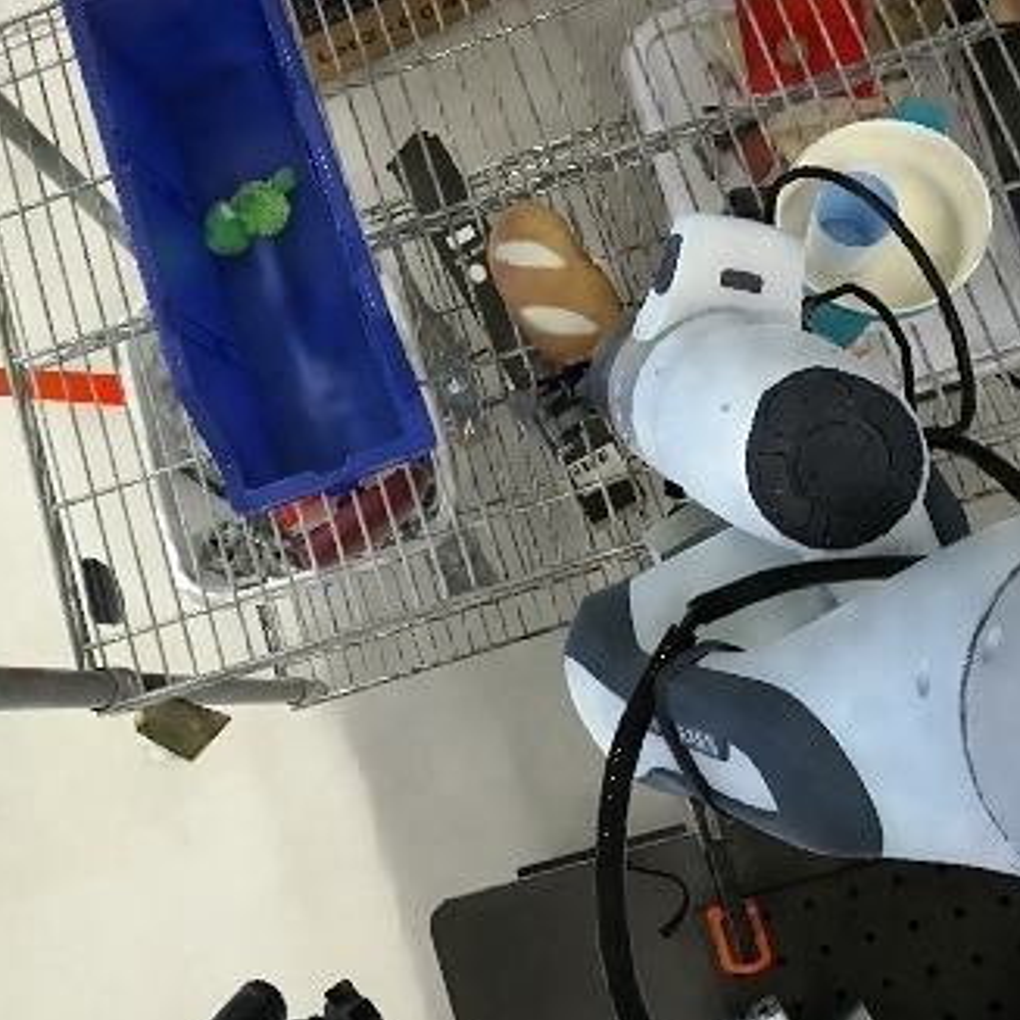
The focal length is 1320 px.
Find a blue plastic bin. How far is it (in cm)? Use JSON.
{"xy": [307, 307], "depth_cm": 93.1}
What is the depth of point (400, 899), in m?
1.537
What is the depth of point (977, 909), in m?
0.740
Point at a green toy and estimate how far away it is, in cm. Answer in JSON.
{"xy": [260, 219], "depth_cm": 91.7}
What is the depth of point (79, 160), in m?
1.801
